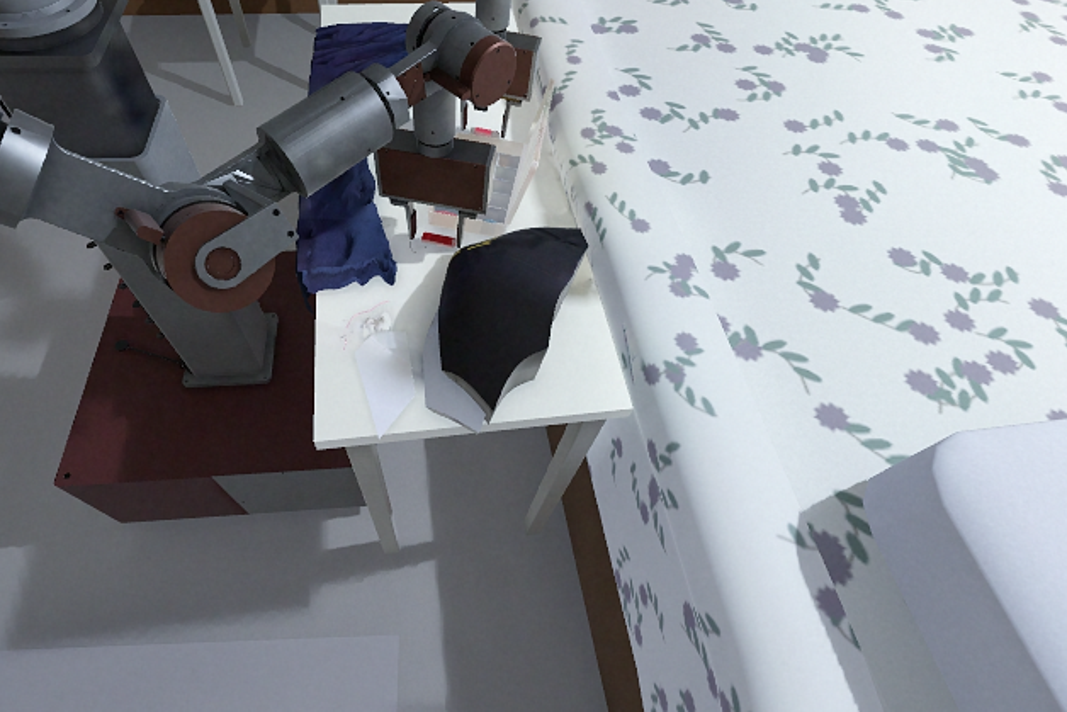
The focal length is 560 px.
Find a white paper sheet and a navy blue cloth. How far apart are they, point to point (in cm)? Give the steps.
White paper sheet: pixel (379, 378), depth ≈ 72.3 cm
Navy blue cloth: pixel (349, 233), depth ≈ 85.0 cm
Gap across the image ≈ 22.2 cm
Depth gap = 85.0 - 72.3 = 12.7 cm
Straight-line distance = √(gap across the image² + depth gap²) = √(22.2² + 12.7²) = 25.6 cm
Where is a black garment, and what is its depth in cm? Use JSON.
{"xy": [490, 284], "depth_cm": 70.3}
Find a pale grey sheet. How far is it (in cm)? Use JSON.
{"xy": [437, 386], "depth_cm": 70.0}
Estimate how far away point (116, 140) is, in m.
0.705
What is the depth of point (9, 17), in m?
0.586
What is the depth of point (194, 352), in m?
1.103
